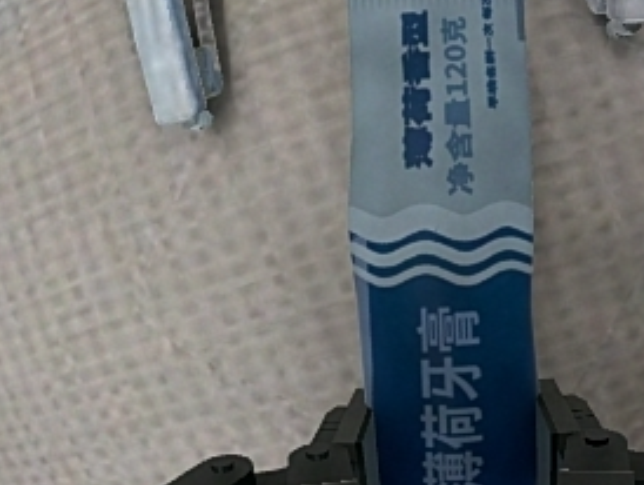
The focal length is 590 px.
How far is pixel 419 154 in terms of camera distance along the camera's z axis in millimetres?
134

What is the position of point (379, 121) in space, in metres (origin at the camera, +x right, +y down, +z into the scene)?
(0.013, -0.029, 0.138)

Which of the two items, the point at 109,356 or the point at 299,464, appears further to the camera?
the point at 109,356

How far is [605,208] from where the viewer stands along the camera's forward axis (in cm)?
18.6

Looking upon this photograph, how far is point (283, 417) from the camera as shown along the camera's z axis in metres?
0.22

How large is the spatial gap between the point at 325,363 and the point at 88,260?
0.10 m

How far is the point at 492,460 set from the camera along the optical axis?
0.401 feet

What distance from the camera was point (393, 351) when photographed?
130 mm

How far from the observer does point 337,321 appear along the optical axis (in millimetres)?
208

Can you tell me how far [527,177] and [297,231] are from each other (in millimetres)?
94

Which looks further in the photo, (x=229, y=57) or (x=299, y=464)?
(x=229, y=57)

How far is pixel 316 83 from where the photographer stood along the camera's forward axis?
20.0 centimetres

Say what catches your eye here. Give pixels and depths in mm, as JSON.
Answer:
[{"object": "silver metal folding stand", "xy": [153, 8], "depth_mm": 165}]

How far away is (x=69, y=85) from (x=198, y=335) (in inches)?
4.35

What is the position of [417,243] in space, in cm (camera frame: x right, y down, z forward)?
(2.1, 0.0, 13.2)

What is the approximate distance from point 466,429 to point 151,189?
0.479ft

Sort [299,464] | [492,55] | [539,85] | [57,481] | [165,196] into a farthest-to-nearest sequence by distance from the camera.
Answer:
[57,481] → [165,196] → [539,85] → [492,55] → [299,464]

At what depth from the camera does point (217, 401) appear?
220mm
